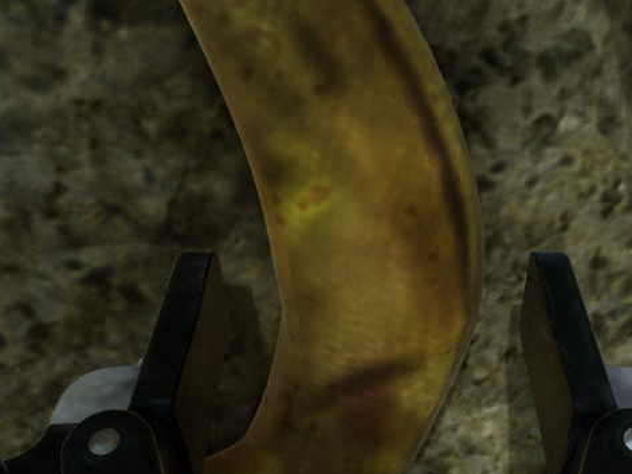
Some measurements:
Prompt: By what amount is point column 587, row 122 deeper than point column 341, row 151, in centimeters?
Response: 4.0 centimeters

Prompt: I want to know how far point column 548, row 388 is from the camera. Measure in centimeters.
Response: 12.1 centimeters

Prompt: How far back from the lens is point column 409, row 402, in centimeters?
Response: 14.2 centimeters

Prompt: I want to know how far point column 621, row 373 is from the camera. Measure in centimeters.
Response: 11.2 centimeters

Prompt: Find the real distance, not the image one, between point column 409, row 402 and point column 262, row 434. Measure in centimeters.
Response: 3.7 centimeters

